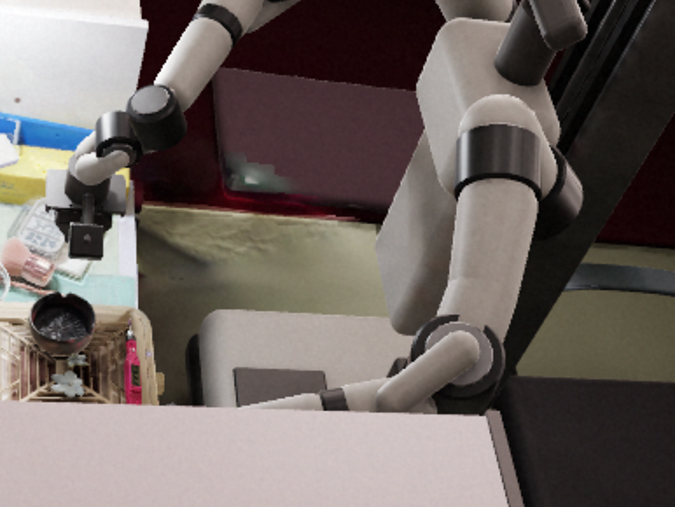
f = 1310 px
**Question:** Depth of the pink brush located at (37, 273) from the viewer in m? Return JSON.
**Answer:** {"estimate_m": 1.80}

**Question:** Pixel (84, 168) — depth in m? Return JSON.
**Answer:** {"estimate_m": 1.61}

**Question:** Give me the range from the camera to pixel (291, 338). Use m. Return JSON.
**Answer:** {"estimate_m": 2.13}

